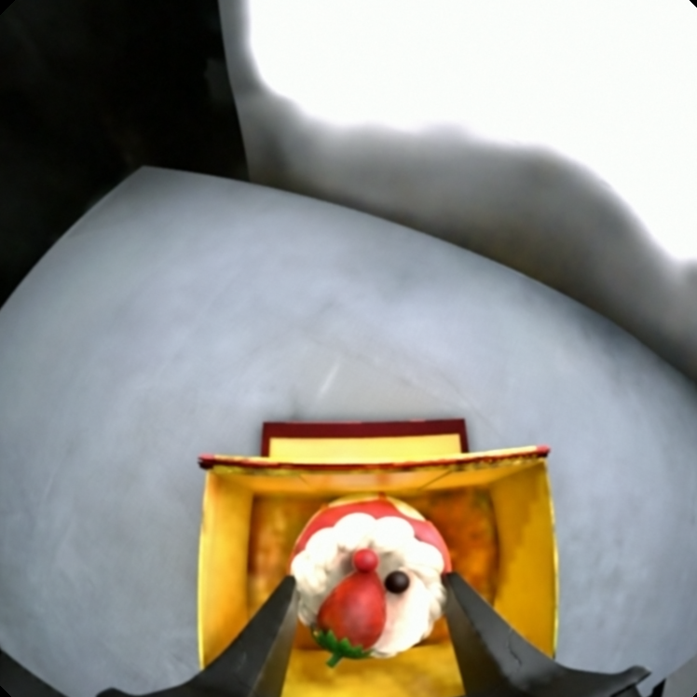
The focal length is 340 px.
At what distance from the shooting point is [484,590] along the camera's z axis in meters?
0.13

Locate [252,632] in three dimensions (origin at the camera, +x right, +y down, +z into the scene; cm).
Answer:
(-2.8, 8.0, 6.8)

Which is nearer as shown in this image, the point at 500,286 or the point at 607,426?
the point at 607,426

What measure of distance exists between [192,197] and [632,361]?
20.66 inches

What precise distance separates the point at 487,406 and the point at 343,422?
0.345 feet

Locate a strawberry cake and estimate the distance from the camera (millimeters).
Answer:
(380, 594), 86 millimeters

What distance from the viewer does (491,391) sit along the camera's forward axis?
0.761 feet

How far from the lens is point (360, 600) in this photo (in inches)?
3.19

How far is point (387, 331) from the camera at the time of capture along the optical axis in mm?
258

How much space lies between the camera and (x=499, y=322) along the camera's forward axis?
0.26 meters

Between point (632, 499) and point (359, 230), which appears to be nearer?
point (632, 499)

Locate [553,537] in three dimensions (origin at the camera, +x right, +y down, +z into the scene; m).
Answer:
(0.078, 0.072, 0.097)

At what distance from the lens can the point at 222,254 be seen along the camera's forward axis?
303mm

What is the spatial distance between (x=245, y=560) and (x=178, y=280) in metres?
0.25

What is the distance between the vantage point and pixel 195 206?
1.140 feet

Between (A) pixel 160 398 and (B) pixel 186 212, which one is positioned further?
(B) pixel 186 212

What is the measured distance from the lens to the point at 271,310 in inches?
10.55

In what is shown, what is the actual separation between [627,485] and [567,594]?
10.2cm
